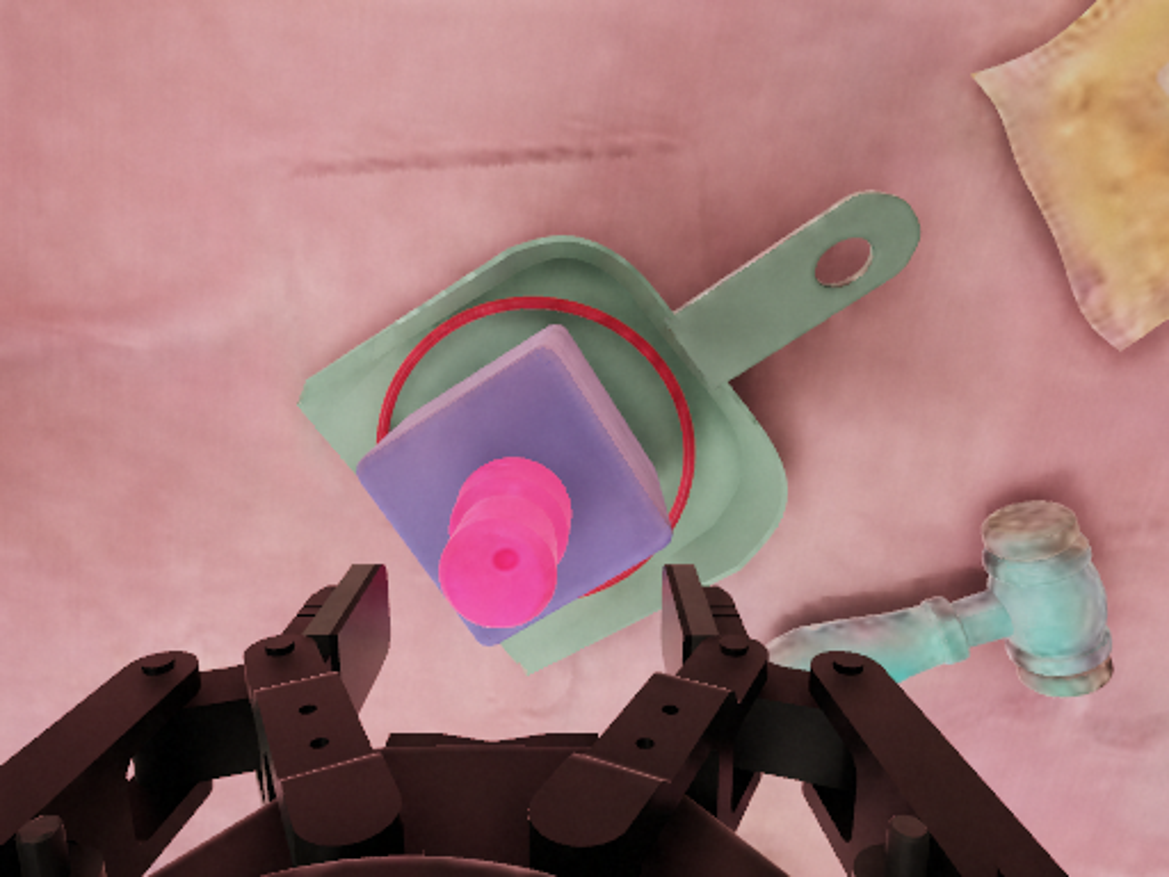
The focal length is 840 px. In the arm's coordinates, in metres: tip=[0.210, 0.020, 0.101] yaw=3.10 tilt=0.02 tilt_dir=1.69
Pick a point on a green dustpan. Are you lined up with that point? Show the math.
Green dustpan: pixel (747, 298)
Going straight down, the gripper lands at: (526, 593)
Offset right in the image ≈ 0.066 m
Offset up in the image ≈ 0.060 m
Image right, in the arm's axes = (cos(yaw), sin(yaw)) = (cos(3.10), sin(3.10)) = (-0.999, 0.042)
Image up, in the arm's axes = (-sin(yaw), cos(yaw)) = (-0.042, -0.999)
Move = offset right · image right + offset up · image up = 0.066 · (-0.999, 0.042) + 0.060 · (-0.042, -0.999) = (-0.068, -0.057) m
Goal = tip + move = (0.210, 0.020) + (-0.068, -0.057) = (0.142, -0.037) m
Length of the move = √((-0.068)² + (-0.057)²) = 0.089 m
Lined up (within 0.02 m)? 0.089 ≥ 0.02, so no
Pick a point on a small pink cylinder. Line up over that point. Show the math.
Small pink cylinder: pixel (508, 537)
Going straight down, the gripper lands at: (526, 593)
Offset right in the image ≈ -0.005 m
Offset up in the image ≈ 0.014 m
Image right, in the arm's axes = (cos(yaw), sin(yaw)) = (cos(3.10), sin(3.10)) = (-0.999, 0.042)
Image up, in the arm's axes = (-sin(yaw), cos(yaw)) = (-0.042, -0.999)
Move = offset right · image right + offset up · image up = -0.005 · (-0.999, 0.042) + 0.014 · (-0.042, -0.999) = (0.004, -0.014) m
Goal = tip + move = (0.210, 0.020) + (0.004, -0.014) = (0.214, 0.006) m
Length of the move = √(0.004² + (-0.014)²) = 0.015 m
Already lined up (within 0.02 m)? 0.015 < 0.02, so yes
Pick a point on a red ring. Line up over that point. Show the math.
Red ring: pixel (681, 407)
Going straight down, the gripper lands at: (526, 593)
Offset right in the image ≈ 0.048 m
Offset up in the image ≈ 0.020 m
Image right, in the arm's axes = (cos(yaw), sin(yaw)) = (cos(3.10), sin(3.10)) = (-0.999, 0.042)
Image up, in the arm's axes = (-sin(yaw), cos(yaw)) = (-0.042, -0.999)
Move = offset right · image right + offset up · image up = 0.048 · (-0.999, 0.042) + 0.020 · (-0.042, -0.999) = (-0.049, -0.018) m
Goal = tip + move = (0.210, 0.020) + (-0.049, -0.018) = (0.161, 0.002) m
Length of the move = √((-0.049)² + (-0.018)²) = 0.052 m
Already lined up (within 0.02 m)? 0.052 ≥ 0.02, so no
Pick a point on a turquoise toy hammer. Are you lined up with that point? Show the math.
Turquoise toy hammer: pixel (1028, 608)
Going straight down, the gripper lands at: (526, 593)
Offset right in the image ≈ 0.168 m
Offset up in the image ≈ -0.047 m
Image right, in the arm's axes = (cos(yaw), sin(yaw)) = (cos(3.10), sin(3.10)) = (-0.999, 0.042)
Image up, in the arm's axes = (-sin(yaw), cos(yaw)) = (-0.042, -0.999)
Move = offset right · image right + offset up · image up = 0.168 · (-0.999, 0.042) + (-0.047) · (-0.042, -0.999) = (-0.166, 0.054) m
Goal = tip + move = (0.210, 0.020) + (-0.166, 0.054) = (0.044, 0.074) m
Length of the move = √((-0.166)² + 0.054²) = 0.175 m
Lined up (within 0.02 m)? 0.175 ≥ 0.02, so no
